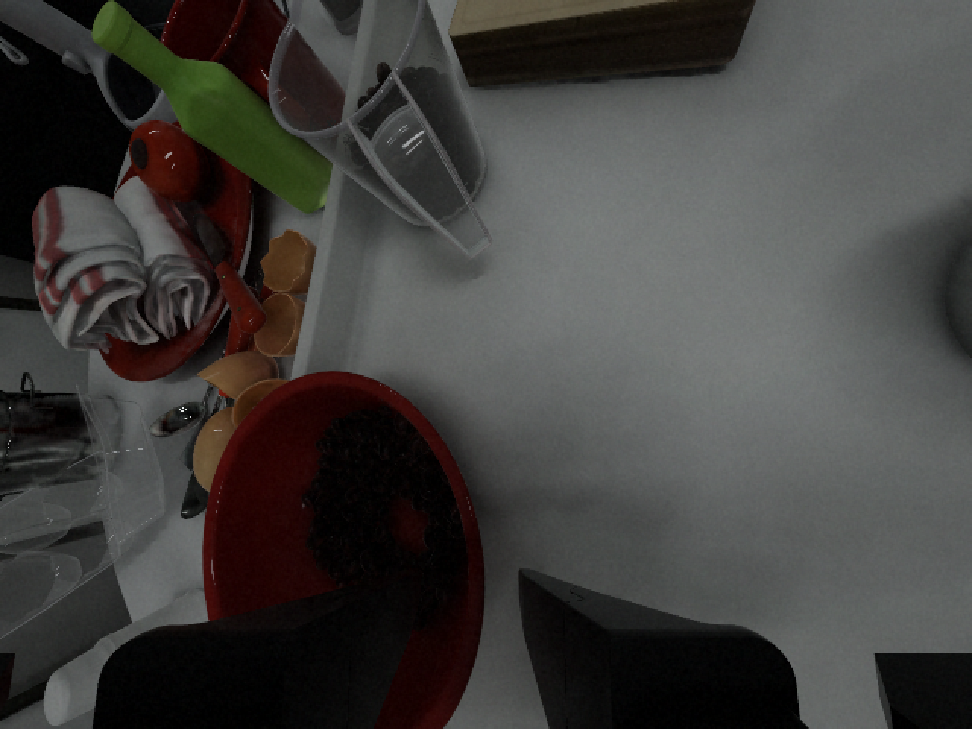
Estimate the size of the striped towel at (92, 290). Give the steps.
Real size ~ 15.5 cm
Edge pixels: (71, 186), (105, 353)
Size in pixels = sqrt((105 - 71)**2 + (353 - 186)**2) = 170 px
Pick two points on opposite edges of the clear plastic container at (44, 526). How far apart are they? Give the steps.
Real size ~ 21.0 cm
Edge pixels: (5, 636), (142, 411)
Size in pixels = sqrt((142 - 5)**2 + (636 - 411)**2) = 263 px
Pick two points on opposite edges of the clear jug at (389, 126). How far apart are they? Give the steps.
Real size ~ 7.4 cm
Edge pixels: (319, 153), (464, 99)
Size in pixels = sqrt((464 - 319)**2 + (153 - 99)**2) = 155 px
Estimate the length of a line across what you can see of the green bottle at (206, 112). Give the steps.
Real size ~ 4.5 cm
Edge pixels: (187, 134), (238, 77)
Size in pixels = sqrt((238 - 187)**2 + (134 - 77)**2) = 76 px
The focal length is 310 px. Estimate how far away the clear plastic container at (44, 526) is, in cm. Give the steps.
Depth = focal length * real size / size in pixels = 310 * 21.0 / 263 = 24.8 cm
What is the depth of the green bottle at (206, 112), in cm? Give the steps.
Depth = focal length * real size / size in pixels = 310 * 4.5 / 76 = 18.4 cm
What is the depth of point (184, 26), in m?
0.215
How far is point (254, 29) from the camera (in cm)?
18.7
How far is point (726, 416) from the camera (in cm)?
13.8
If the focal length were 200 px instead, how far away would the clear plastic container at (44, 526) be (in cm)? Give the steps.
Depth = focal length * real size / size in pixels = 200 * 21.0 / 263 = 16.0 cm
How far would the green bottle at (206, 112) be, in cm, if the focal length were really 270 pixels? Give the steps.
Depth = focal length * real size / size in pixels = 270 * 4.5 / 76 = 16.0 cm
